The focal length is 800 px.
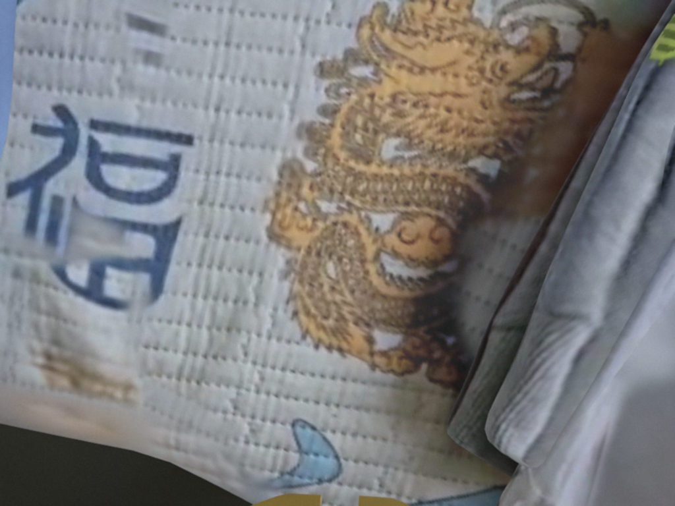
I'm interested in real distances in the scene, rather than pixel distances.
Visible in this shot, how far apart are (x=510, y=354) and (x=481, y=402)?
2.4cm

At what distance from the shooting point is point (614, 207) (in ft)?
0.83

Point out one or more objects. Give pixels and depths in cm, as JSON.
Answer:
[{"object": "grey folded garment", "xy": [631, 223], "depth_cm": 25.2}]

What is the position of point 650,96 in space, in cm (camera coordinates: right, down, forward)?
(9.6, -4.8, 24.6)

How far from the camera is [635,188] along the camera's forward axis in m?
0.25

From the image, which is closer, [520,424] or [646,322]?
[646,322]

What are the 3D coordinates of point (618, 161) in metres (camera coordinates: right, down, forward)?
(0.088, -0.029, 0.250)

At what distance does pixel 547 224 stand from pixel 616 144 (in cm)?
3.7

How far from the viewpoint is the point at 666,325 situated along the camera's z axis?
251mm

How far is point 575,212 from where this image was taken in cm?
26.0

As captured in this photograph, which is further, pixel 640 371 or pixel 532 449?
pixel 532 449

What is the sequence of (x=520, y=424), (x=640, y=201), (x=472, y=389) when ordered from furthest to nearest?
(x=472, y=389), (x=520, y=424), (x=640, y=201)

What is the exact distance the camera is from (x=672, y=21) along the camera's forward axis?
0.25 m

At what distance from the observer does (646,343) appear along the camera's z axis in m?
0.25

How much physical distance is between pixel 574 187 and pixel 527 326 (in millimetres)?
51

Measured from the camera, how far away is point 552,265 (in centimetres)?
26.3

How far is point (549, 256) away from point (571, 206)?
0.02 meters

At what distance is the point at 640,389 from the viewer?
0.843ft
